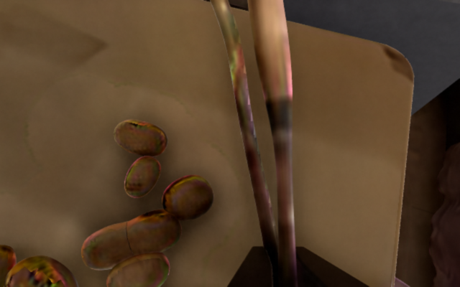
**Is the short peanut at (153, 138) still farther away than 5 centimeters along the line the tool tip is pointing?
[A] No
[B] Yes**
[A]

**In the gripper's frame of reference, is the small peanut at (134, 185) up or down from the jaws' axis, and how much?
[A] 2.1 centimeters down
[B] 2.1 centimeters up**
[B]

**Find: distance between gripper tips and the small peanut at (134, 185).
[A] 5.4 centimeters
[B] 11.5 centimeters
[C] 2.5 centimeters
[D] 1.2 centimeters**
[A]

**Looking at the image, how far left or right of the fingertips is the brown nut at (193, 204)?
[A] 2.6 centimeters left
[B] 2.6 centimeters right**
[A]

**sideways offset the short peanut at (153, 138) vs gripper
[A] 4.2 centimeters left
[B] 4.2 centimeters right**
[A]

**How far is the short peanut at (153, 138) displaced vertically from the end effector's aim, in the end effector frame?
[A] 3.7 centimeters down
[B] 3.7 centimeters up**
[B]

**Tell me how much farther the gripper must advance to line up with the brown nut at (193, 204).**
0.6 centimeters

